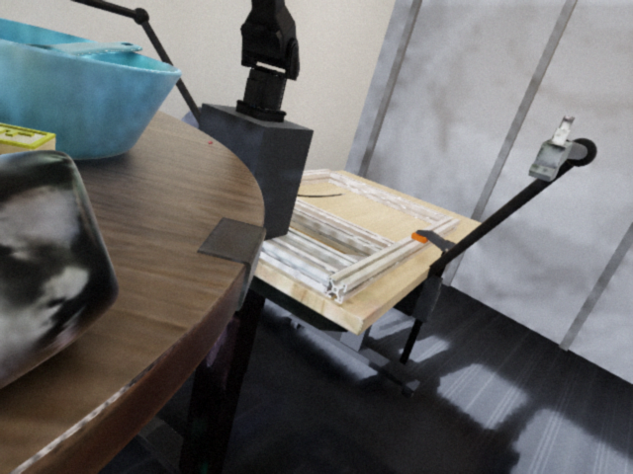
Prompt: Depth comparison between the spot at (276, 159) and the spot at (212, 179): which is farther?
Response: Farther: the spot at (276, 159)

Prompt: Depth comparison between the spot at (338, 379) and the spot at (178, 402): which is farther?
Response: Farther: the spot at (338, 379)

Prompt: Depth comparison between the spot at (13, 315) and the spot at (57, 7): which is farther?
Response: Farther: the spot at (57, 7)

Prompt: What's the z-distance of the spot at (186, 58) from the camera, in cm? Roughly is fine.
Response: About 198 cm from the camera.

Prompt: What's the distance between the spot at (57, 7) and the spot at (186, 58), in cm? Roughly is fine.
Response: Around 56 cm, point to point.

